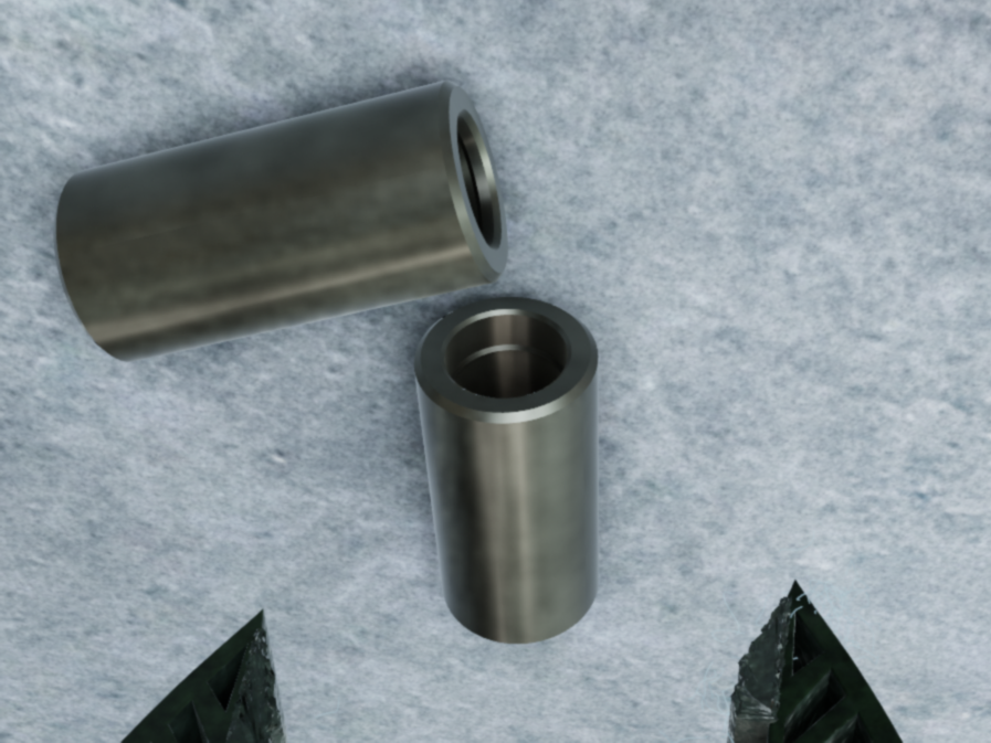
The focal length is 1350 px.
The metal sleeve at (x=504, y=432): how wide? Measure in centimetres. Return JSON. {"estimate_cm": 1.7}
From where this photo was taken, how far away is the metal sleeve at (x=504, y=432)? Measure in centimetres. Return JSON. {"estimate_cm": 12.6}
